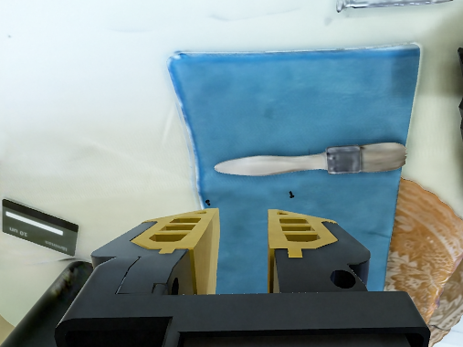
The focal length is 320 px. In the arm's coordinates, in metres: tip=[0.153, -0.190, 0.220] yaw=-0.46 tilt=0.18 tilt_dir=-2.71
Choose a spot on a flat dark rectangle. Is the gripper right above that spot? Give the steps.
Flat dark rectangle: at (42, 228)
Going straight down, the gripper lands at: (267, 118)
Error right in the image ≈ -0.255 m
Error up in the image ≈ -0.148 m
Image right, in the arm's axes = (cos(yaw), sin(yaw)) = (cos(-0.46), sin(-0.46)) = (0.896, -0.444)
Image up, in the arm's axes = (-sin(yaw), cos(yaw)) = (0.444, 0.896)
Move = error right × image right + error up × image up = -0.255 × (0.896, -0.444) + (-0.148) × (0.444, 0.896) = (-0.294, -0.019) m
Goal = tip + move = (0.153, -0.190) + (-0.294, -0.019) = (-0.141, -0.209) m
Distance to move = √((-0.294)² + (-0.019)²) = 0.295 m
Lined up (within 0.02 m)? 0.295 ≥ 0.02, so no
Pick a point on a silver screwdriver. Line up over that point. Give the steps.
Silver screwdriver: at (341, 0)
Going straight down, the gripper lands at: (267, 118)
Error right in the image ≈ 0.050 m
Error up in the image ≈ 0.092 m
Image right, in the arm's axes = (cos(yaw), sin(yaw)) = (cos(-0.46), sin(-0.46)) = (0.896, -0.444)
Image up, in the arm's axes = (-sin(yaw), cos(yaw)) = (0.444, 0.896)
Move = error right × image right + error up × image up = 0.050 × (0.896, -0.444) + 0.092 × (0.444, 0.896) = (0.086, 0.060) m
Goal = tip + move = (0.153, -0.190) + (0.086, 0.060) = (0.239, -0.130) m
Distance to move = √(0.086² + 0.060²) = 0.105 m
Lined up before the move (within 0.02 m)? 0.105 ≥ 0.02, so no
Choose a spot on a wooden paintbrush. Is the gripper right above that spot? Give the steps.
Wooden paintbrush: at (380, 152)
Going straight down, the gripper lands at: (267, 118)
Error right in the image ≈ 0.093 m
Error up in the image ≈ -0.021 m
Image right, in the arm's axes = (cos(yaw), sin(yaw)) = (cos(-0.46), sin(-0.46)) = (0.896, -0.444)
Image up, in the arm's axes = (-sin(yaw), cos(yaw)) = (0.444, 0.896)
Move = error right × image right + error up × image up = 0.093 × (0.896, -0.444) + (-0.021) × (0.444, 0.896) = (0.074, -0.060) m
Goal = tip + move = (0.153, -0.190) + (0.074, -0.060) = (0.227, -0.250) m
Distance to move = √(0.074² + (-0.060)²) = 0.095 m
Lined up (within 0.02 m)? 0.095 ≥ 0.02, so no
